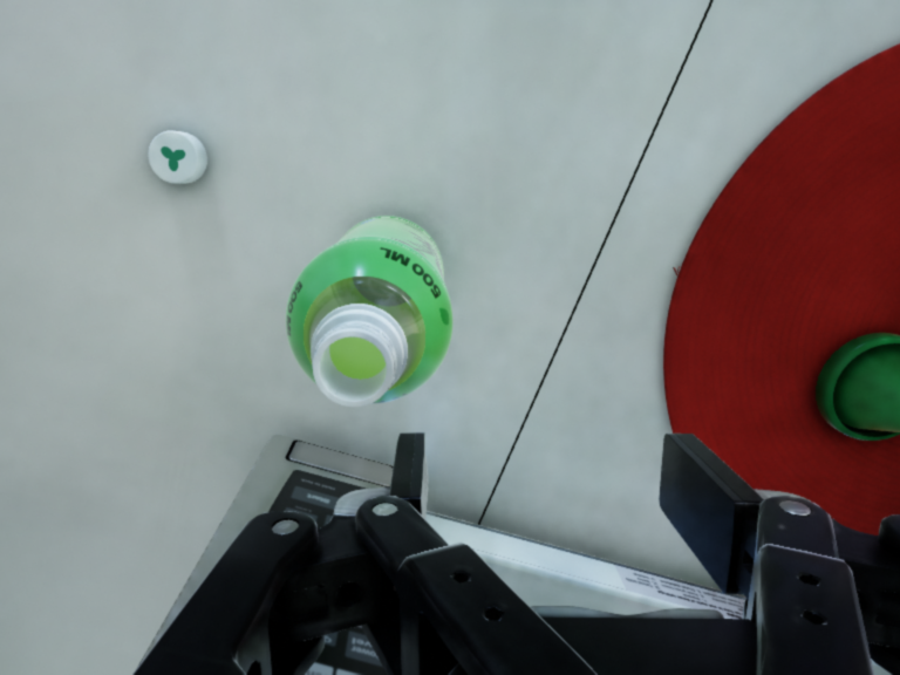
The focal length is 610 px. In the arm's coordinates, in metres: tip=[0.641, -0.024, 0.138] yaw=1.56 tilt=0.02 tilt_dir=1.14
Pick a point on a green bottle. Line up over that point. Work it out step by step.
Green bottle: pixel (363, 291)
Spot straight below the gripper: (473, 295)
Error right in the image ≈ -0.052 m
Error up in the image ≈ 0.035 m
Image right, in the arm's axes = (cos(yaw), sin(yaw)) = (cos(1.56), sin(1.56)) = (0.011, 1.000)
Image up, in the arm's axes = (-sin(yaw), cos(yaw)) = (-1.000, 0.011)
Move = error right × image right + error up × image up = -0.052 × (0.011, 1.000) + 0.035 × (-1.000, 0.011) = (-0.036, -0.052) m
New position = tip + move = (0.641, -0.024) + (-0.036, -0.052) = (0.605, -0.076) m
Length of the move = √((-0.036)² + (-0.052)²) = 0.063 m
Lined up before the move (within 0.02 m)? 0.063 ≥ 0.02, so no
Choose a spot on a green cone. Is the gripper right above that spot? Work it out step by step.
Green cone: pixel (895, 395)
Spot straight below the gripper: (473, 295)
Error right in the image ≈ 0.240 m
Error up in the image ≈ -0.054 m
Image right, in the arm's axes = (cos(yaw), sin(yaw)) = (cos(1.56), sin(1.56)) = (0.011, 1.000)
Image up, in the arm's axes = (-sin(yaw), cos(yaw)) = (-1.000, 0.011)
Move = error right × image right + error up × image up = 0.240 × (0.011, 1.000) + (-0.054) × (-1.000, 0.011) = (0.057, 0.239) m
New position = tip + move = (0.641, -0.024) + (0.057, 0.239) = (0.698, 0.215) m
Length of the move = √(0.057² + 0.239²) = 0.246 m
Lined up (within 0.02 m)? 0.246 ≥ 0.02, so no
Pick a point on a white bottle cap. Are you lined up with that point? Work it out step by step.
White bottle cap: pixel (188, 166)
Spot straight below the gripper: (473, 295)
Error right in the image ≈ -0.167 m
Error up in the image ≈ 0.081 m
Image right, in the arm's axes = (cos(yaw), sin(yaw)) = (cos(1.56), sin(1.56)) = (0.011, 1.000)
Image up, in the arm's axes = (-sin(yaw), cos(yaw)) = (-1.000, 0.011)
Move = error right × image right + error up × image up = -0.167 × (0.011, 1.000) + 0.081 × (-1.000, 0.011) = (-0.083, -0.166) m
New position = tip + move = (0.641, -0.024) + (-0.083, -0.166) = (0.558, -0.190) m
Length of the move = √((-0.083)² + (-0.166)²) = 0.186 m
Lined up (within 0.02 m)? 0.186 ≥ 0.02, so no
